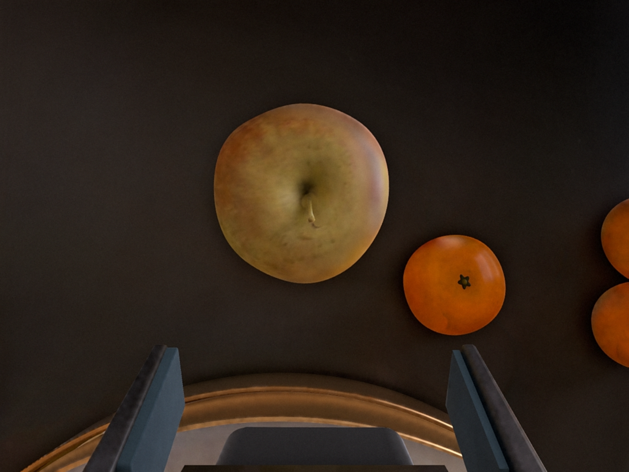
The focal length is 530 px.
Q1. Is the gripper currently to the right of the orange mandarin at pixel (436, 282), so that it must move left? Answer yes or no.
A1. no

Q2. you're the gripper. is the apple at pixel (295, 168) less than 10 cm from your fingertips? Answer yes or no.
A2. yes

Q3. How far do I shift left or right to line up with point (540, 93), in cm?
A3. right 11.9 cm

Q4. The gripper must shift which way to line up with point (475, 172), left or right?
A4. right

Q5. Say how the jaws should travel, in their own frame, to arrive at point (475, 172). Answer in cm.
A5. right 8.4 cm, then up 2.1 cm, then forward 13.7 cm

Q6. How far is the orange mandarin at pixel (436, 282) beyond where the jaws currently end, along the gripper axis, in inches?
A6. 3.2 in

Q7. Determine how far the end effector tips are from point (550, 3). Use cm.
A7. 24.5 cm

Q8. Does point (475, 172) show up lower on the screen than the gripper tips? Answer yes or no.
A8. no

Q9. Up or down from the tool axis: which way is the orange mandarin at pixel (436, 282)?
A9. down

